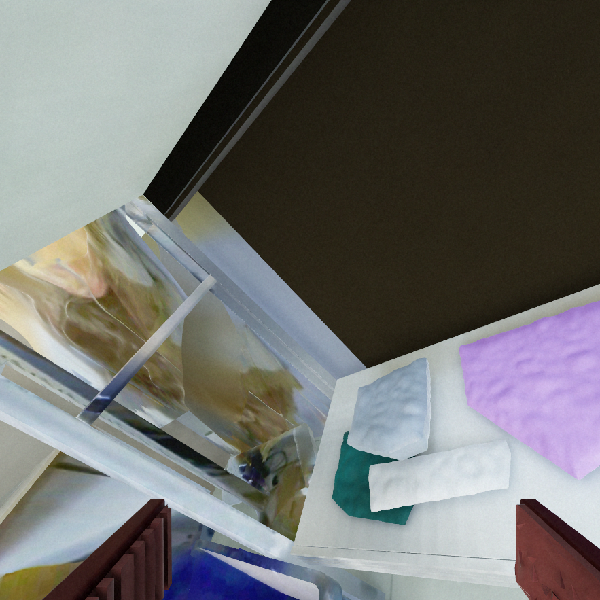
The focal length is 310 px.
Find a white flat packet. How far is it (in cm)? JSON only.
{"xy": [459, 479], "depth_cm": 40.3}
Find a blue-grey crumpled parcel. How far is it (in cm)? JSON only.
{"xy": [406, 405], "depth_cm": 48.2}
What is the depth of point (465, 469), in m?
0.408
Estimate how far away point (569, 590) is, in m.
0.063
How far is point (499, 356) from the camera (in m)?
0.494
